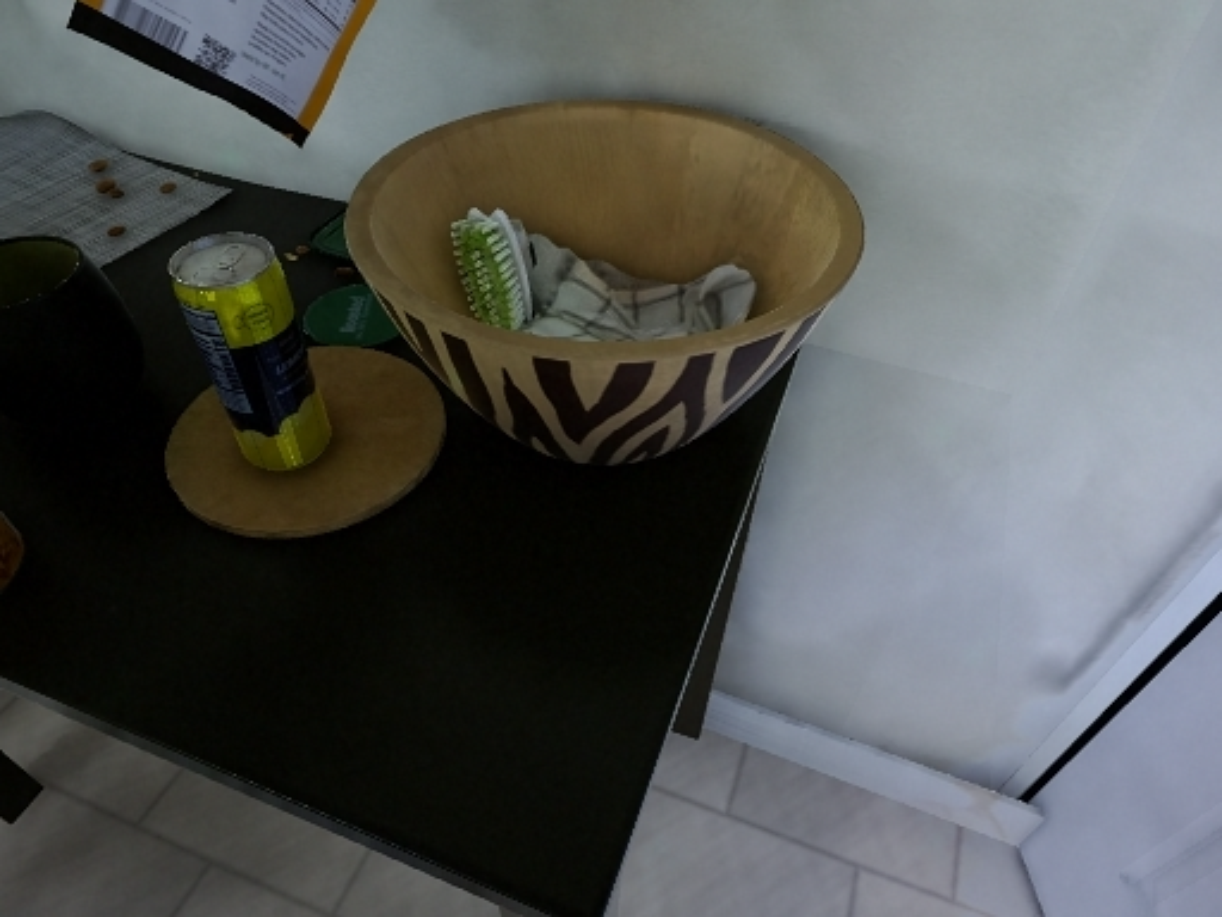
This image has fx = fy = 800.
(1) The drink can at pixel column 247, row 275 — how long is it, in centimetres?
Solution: 14.7
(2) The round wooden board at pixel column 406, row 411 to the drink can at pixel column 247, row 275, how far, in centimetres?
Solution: 15.6
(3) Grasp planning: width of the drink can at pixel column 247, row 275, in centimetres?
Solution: 5.5
